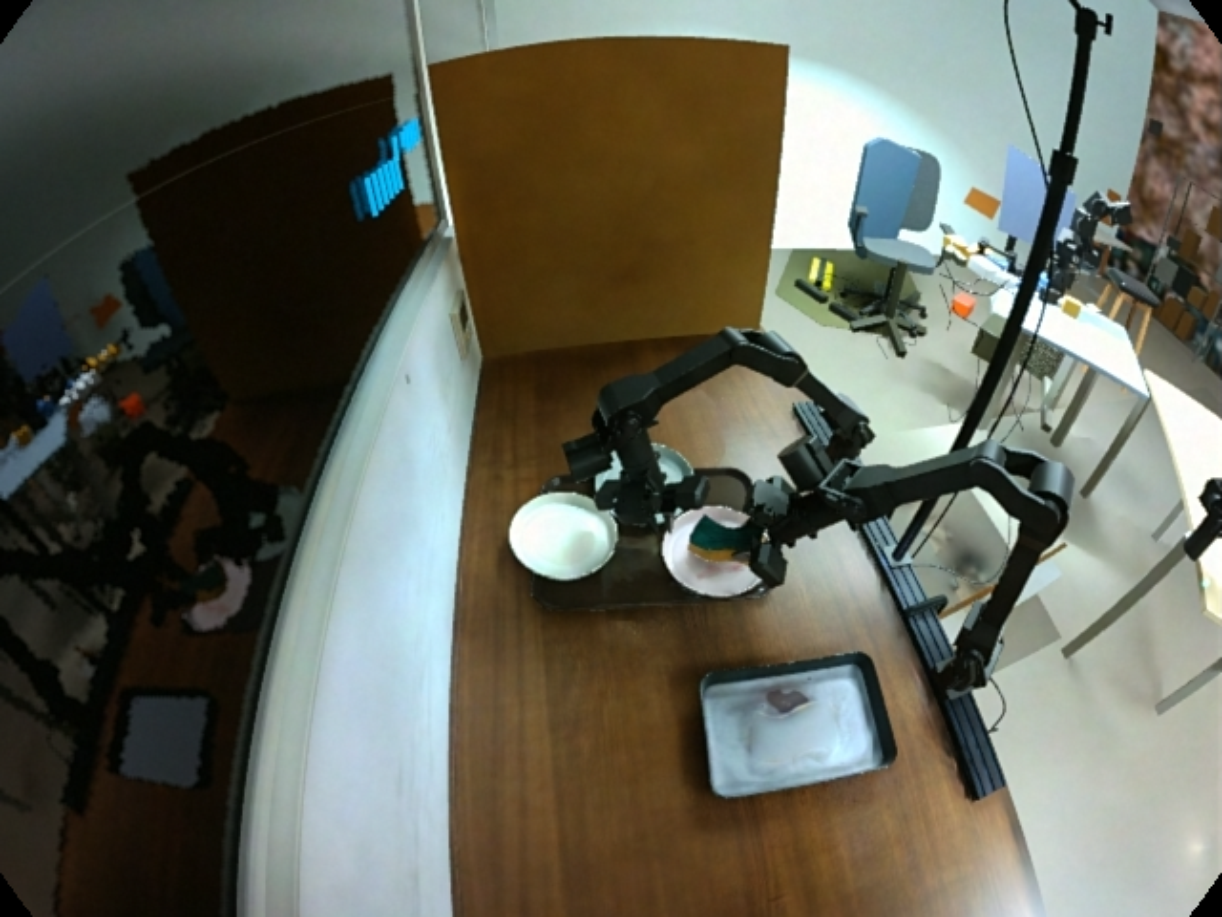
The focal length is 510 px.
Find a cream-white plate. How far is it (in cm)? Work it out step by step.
Location: (568, 524)
Edge pixels: (510, 535), (616, 535)
Span in pixels = 616 - 510 = 106 px
Real span ≈ 18.6 cm
Distance = focal length × real span / span in pixels = 510 × 18.6 / 106 = 89.5 cm
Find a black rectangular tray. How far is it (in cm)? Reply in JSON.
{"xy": [841, 738], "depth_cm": 59.3}
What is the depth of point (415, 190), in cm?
88.3
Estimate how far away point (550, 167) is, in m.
0.998
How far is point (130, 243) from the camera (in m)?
0.205
